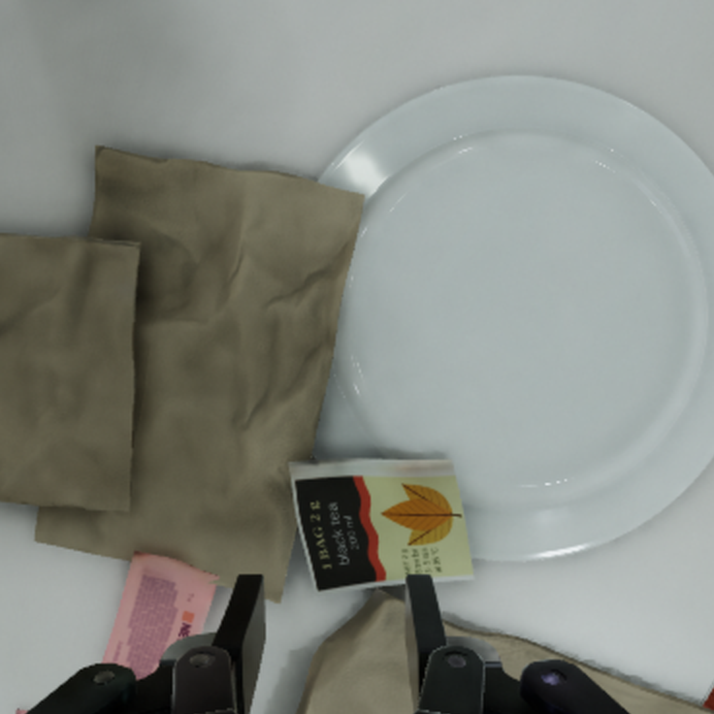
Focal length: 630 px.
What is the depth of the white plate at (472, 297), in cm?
24.6
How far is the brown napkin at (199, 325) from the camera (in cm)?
24.8
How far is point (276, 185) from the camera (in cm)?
24.1
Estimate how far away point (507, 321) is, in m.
0.235
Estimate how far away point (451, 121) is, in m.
0.242
